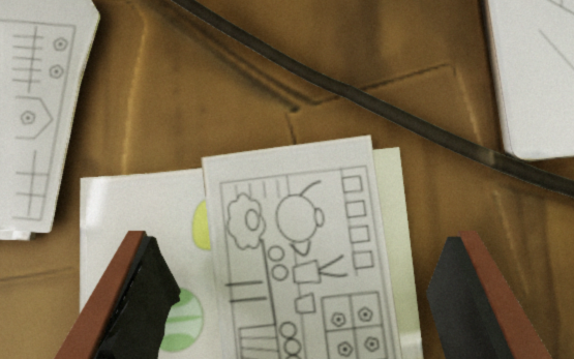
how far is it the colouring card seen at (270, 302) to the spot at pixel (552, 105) approximately 114 mm
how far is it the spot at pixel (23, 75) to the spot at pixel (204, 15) approximately 65 mm
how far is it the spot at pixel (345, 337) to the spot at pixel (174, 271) approximately 60 mm
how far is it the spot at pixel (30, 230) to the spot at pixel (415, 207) approximately 126 mm
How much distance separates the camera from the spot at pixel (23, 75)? approximately 128 mm
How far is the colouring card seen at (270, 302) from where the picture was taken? approximately 120 mm
